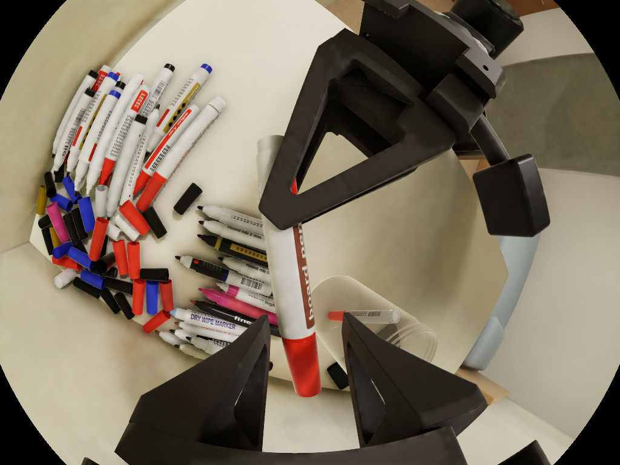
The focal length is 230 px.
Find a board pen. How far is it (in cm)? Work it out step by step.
Position in the image: (286, 296)
Edge pixels: (270, 279), (308, 273)
Apparent span = √((308 - 270)² + (279 - 273)²) = 38 px
Physical span ≈ 1.7 cm
Depth = focal length × physical span / apparent span = 230 × 1.7 / 38 = 10.3 cm
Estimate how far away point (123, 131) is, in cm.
17.6
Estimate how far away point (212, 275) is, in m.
0.26
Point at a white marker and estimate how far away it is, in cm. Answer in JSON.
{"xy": [208, 112], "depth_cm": 22.0}
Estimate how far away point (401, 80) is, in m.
0.07
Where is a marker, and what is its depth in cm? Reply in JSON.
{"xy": [244, 298], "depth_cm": 27.8}
